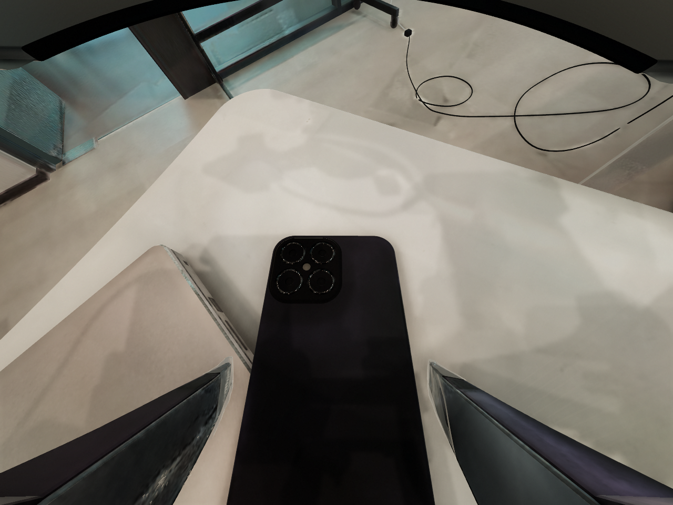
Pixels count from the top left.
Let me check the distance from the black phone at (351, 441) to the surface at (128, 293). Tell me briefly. Approximately 16.2 centimeters.
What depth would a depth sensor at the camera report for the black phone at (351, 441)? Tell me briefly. About 8.7 centimeters from the camera.
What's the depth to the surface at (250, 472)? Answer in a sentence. The camera is 8.2 centimeters from the surface at (250, 472).
